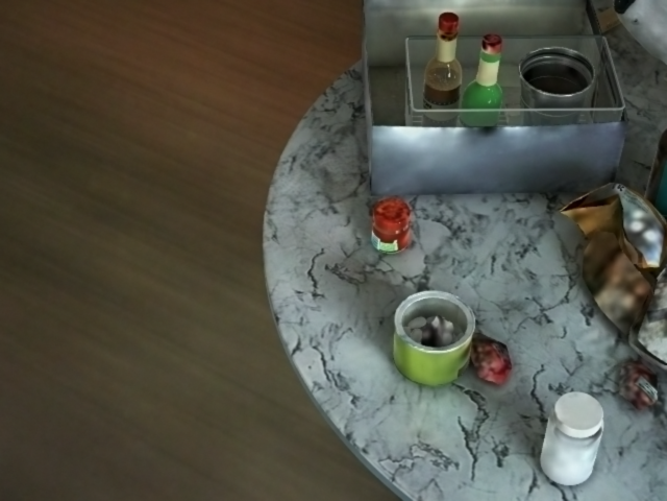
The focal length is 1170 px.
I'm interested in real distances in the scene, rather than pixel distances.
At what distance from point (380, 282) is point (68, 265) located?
3.936 feet

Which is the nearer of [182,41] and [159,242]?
[159,242]

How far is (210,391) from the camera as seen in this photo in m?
2.188

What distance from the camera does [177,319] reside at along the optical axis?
231.0 centimetres

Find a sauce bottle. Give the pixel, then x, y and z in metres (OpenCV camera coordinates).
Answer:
(446, 69), at (0.142, -0.227, 1.466)

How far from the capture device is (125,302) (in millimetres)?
2343

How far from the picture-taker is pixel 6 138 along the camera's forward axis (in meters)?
2.688

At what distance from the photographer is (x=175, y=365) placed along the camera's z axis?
2231 millimetres

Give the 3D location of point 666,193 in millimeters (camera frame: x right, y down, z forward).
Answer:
(390, -66, 1369)

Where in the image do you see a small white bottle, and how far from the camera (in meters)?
(573, 464), 1.152 meters

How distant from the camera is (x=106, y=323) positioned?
2.305 meters

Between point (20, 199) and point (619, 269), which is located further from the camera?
point (20, 199)

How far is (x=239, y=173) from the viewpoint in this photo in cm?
260.3

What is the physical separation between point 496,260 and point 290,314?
25.9 centimetres

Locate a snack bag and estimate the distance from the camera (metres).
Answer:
(633,227), 1.343 metres

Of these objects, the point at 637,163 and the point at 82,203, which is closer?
the point at 637,163

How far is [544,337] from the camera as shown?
4.318 ft

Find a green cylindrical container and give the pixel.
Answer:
(435,358)

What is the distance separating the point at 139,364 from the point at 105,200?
0.467 m

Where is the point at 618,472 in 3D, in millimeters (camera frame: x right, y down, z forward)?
(291, 226, 1194)

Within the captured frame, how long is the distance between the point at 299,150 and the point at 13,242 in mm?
1123
